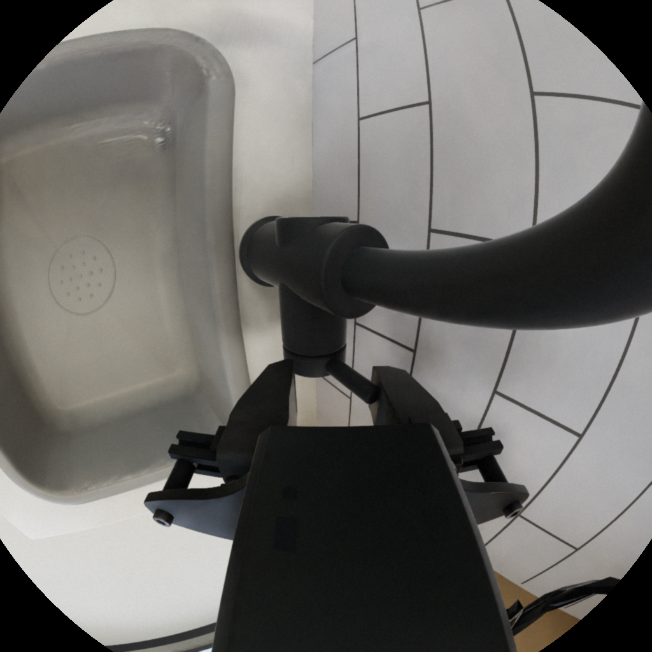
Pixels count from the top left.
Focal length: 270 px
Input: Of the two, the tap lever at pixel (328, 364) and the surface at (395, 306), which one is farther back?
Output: tap lever at pixel (328, 364)
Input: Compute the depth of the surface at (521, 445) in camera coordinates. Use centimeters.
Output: 7.3
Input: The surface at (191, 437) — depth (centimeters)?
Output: 6.9
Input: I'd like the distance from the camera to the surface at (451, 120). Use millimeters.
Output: 64
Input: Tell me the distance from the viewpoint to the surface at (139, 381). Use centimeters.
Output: 16.2
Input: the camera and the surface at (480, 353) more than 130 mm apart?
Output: no
